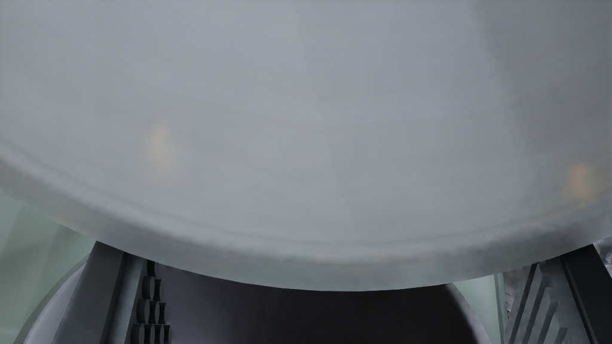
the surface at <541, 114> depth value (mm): 76
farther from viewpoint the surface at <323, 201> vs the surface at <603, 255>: surface at <603, 255>
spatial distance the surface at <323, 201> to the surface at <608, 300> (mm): 39
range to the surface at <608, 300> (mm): 90
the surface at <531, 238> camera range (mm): 81
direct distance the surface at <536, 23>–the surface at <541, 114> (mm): 10
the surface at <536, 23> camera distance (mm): 74
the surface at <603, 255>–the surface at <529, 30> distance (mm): 290
